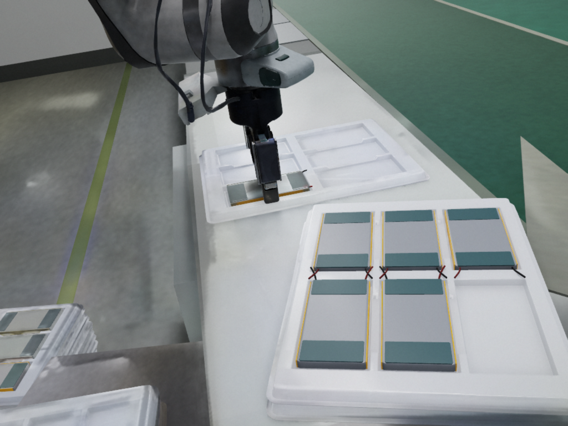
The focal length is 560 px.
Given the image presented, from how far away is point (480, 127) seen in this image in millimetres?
971

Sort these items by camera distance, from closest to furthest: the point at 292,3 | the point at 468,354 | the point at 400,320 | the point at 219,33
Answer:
the point at 468,354 < the point at 400,320 < the point at 219,33 < the point at 292,3

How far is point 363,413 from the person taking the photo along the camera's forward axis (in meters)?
0.47

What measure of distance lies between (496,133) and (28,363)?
916mm

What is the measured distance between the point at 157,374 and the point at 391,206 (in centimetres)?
42.9

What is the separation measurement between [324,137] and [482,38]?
0.72 m

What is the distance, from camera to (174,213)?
1180 mm

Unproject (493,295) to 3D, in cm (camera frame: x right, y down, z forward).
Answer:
(21.0, 8.3, 56.0)

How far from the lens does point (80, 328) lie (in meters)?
1.14

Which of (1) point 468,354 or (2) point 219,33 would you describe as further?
(2) point 219,33

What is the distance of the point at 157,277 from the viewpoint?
202.6 cm

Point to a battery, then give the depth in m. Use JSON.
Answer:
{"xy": [423, 349], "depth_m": 0.493}

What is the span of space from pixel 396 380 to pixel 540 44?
1167mm

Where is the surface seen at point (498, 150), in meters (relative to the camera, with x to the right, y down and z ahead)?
(0.341, -0.100, 0.885)

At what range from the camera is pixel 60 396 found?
2.695 ft

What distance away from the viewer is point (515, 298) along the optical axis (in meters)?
0.55

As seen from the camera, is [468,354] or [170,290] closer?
[468,354]

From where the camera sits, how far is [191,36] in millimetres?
607
